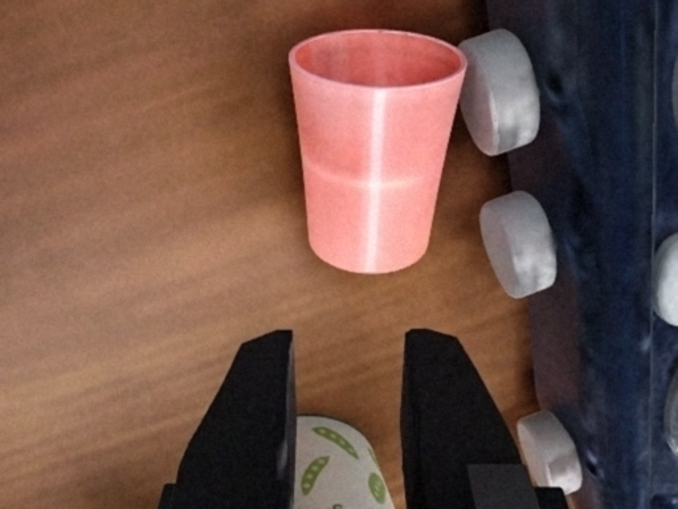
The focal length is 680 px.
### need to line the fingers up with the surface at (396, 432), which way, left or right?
right

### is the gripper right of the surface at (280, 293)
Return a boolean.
true

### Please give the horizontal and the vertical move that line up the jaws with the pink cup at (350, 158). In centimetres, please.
left by 0.0 centimeters, up by 3.5 centimeters

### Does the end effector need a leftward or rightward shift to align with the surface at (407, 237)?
right

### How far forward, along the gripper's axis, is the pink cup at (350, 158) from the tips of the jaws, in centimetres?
3.3 centimeters

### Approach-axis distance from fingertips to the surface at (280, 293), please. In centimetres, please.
6.4 centimeters

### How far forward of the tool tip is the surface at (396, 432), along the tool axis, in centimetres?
7.2 centimeters

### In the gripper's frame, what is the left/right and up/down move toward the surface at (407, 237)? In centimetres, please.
right by 1.4 centimeters, up by 1.2 centimeters

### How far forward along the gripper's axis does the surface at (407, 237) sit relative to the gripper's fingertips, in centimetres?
3.8 centimeters

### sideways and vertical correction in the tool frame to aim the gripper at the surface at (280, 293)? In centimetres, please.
left by 2.1 centimeters, down by 2.2 centimeters

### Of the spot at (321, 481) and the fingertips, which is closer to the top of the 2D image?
the fingertips

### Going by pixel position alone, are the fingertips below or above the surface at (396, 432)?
above

